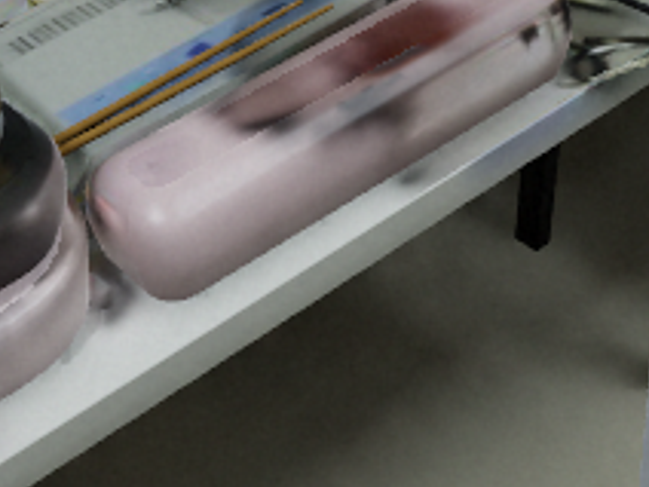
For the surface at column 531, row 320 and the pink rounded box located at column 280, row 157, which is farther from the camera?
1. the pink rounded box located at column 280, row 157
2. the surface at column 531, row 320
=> 2
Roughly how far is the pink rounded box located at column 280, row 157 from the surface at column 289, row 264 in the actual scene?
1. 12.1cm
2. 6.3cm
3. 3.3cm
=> 2
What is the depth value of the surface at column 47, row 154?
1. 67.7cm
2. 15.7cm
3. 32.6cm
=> 1
